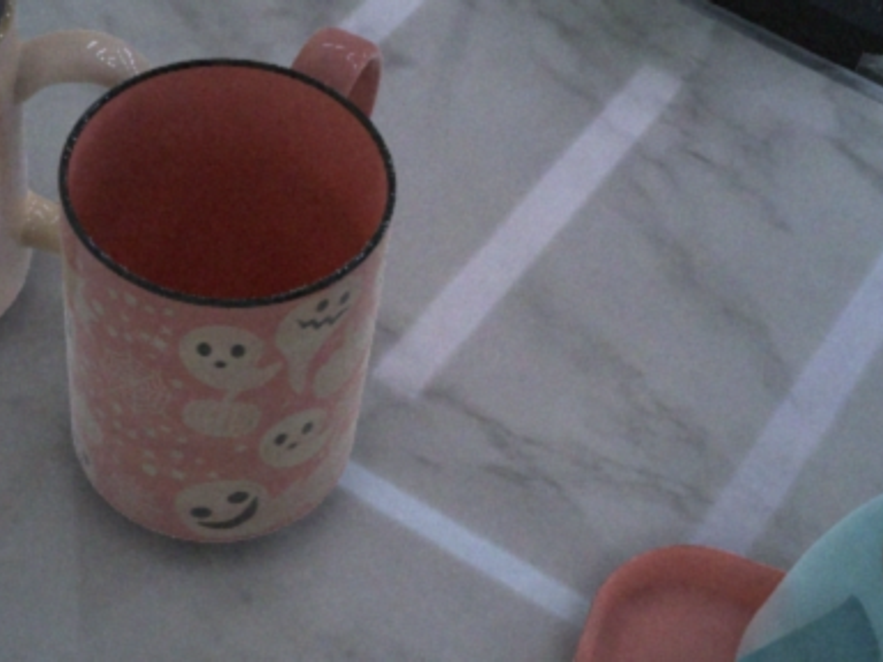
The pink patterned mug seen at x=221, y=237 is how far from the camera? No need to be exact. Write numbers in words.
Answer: Fifty-three centimetres
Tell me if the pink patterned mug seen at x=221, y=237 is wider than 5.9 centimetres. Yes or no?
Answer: Yes
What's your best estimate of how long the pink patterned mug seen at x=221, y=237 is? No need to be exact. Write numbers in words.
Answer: Fourteen centimetres
